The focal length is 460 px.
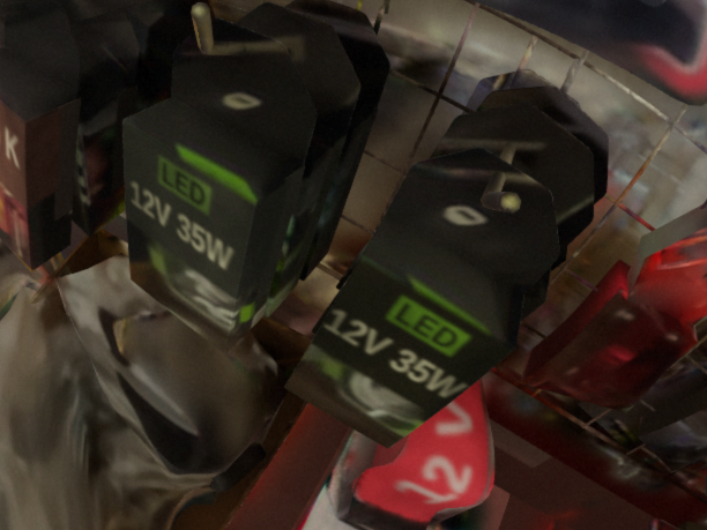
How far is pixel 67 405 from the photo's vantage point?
22.9cm

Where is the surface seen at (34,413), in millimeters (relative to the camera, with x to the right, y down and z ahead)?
(-153, 76, 180)

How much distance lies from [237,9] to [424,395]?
7.98 inches

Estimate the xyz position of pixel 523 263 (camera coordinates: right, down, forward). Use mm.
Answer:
(52, 0, 134)

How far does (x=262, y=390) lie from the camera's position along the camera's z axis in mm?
262

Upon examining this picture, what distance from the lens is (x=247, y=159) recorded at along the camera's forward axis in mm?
139

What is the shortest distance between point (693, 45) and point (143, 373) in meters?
0.250

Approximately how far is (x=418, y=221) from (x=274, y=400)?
0.173 meters

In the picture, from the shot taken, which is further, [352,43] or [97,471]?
[97,471]

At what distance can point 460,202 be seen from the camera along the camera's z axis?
5.13 inches

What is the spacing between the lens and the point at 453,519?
1.007 ft

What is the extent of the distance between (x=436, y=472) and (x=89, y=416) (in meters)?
0.217

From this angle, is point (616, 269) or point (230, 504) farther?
point (230, 504)

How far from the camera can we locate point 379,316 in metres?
0.136

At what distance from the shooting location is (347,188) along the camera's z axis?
0.700ft

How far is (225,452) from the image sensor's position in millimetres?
220

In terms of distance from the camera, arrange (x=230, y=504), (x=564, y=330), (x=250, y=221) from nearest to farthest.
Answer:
1. (x=250, y=221)
2. (x=564, y=330)
3. (x=230, y=504)
